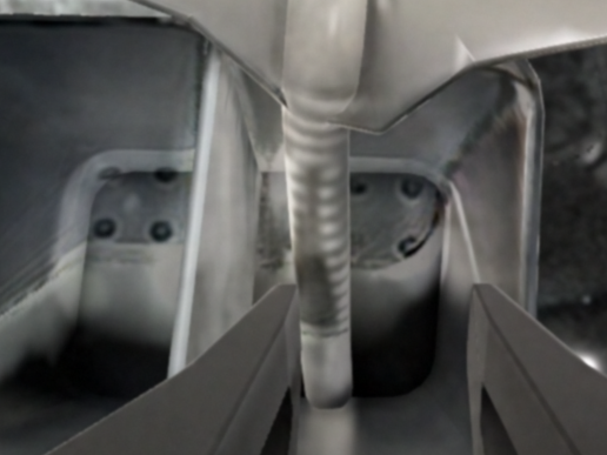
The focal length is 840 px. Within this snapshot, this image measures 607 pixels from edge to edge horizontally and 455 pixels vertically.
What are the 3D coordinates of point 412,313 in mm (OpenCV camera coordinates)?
(32, 25, 245)

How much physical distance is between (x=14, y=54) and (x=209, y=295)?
0.060m

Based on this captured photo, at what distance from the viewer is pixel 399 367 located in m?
0.244

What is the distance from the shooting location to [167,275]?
25.3cm

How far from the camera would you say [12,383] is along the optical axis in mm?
217

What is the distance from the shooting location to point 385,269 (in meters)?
0.247

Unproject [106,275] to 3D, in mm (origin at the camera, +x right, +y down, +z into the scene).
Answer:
(-57, 14, 254)

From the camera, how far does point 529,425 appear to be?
0.079m

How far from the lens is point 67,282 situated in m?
0.246

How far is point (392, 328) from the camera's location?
0.245 metres

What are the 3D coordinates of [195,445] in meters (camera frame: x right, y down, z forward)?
(-0.008, 0.017, 0.068)

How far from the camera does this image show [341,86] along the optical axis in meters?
0.133

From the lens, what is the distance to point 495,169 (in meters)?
0.175
